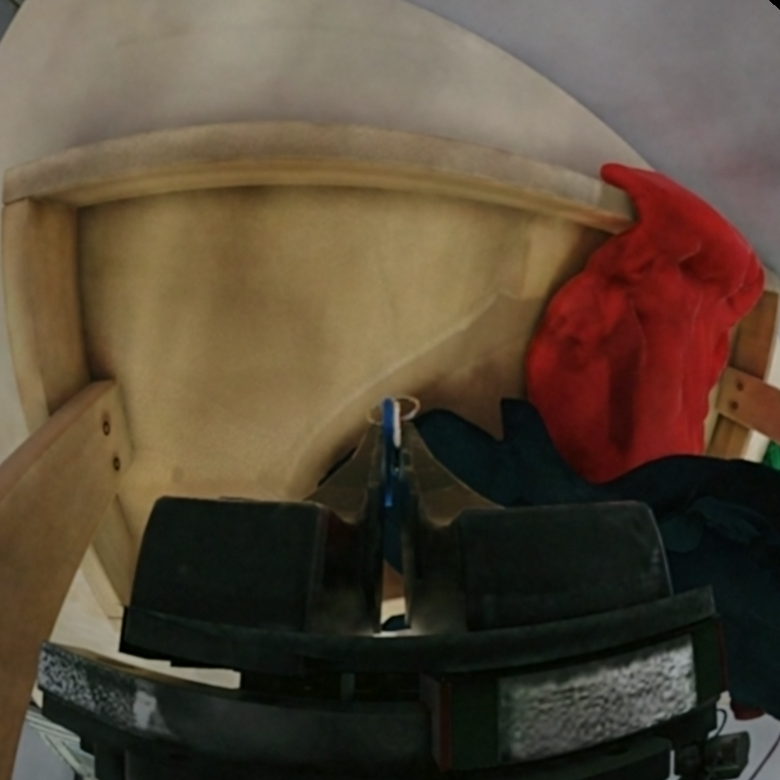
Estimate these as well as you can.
Estimate the straight-line distance from the gripper tips to the surface at x=258, y=9.
=> 9.0 inches.
How far is the surface at x=190, y=47 beyond where the jaws currently end, along the gripper axis?
=> 5.7 inches.
How far must I push the gripper forward so the fingertips line up with the surface at x=657, y=322?
=> 3.4 inches.
side-to-side offset of the surface at x=190, y=47 from fingertips
=> 4.0 inches left.
How far left/right must the TCP travel to sit in line with the surface at x=657, y=322?
=> 6.8 inches right.
